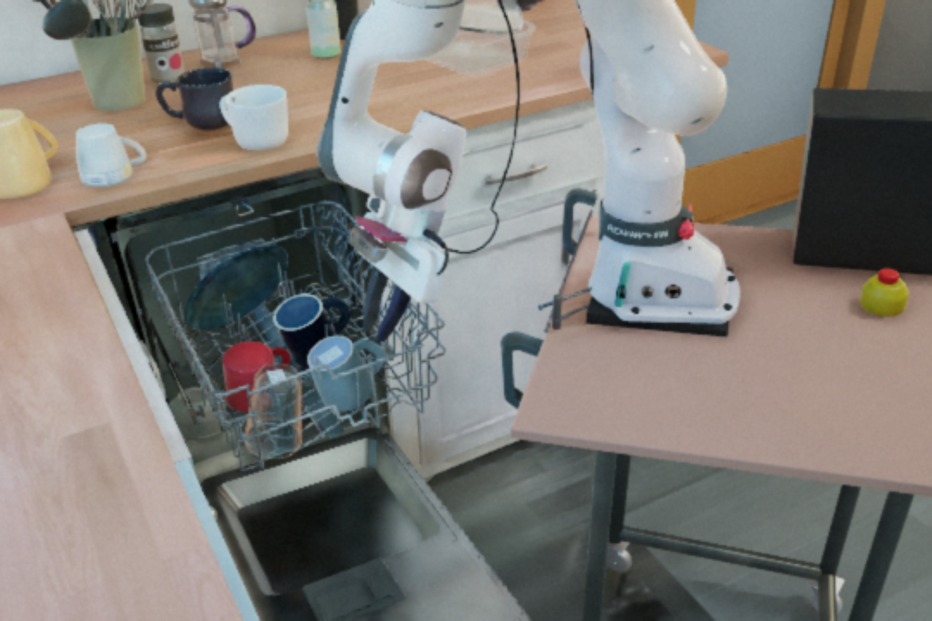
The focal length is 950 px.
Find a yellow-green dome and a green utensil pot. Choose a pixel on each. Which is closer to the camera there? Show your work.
Yellow-green dome: at (886, 288), depth: about 135.5 cm
Green utensil pot: at (97, 62), depth: about 174.7 cm
Depths: 135.5 < 174.7
Closer to the camera: yellow-green dome
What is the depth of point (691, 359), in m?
1.32
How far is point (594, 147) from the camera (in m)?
1.92
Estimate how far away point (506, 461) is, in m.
2.29
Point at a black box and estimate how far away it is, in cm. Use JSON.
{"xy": [893, 176], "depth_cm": 138.8}
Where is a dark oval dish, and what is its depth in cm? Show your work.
Position in the image: (245, 287)
Edges: (186, 324), (285, 250)
Apparent size = sqrt((285 - 186)^2 + (324 - 250)^2) = 124 px
Actual size: about 20.6 cm
Depth = focal length * actual size / apparent size = 950 * 20.6 / 124 = 157.8 cm
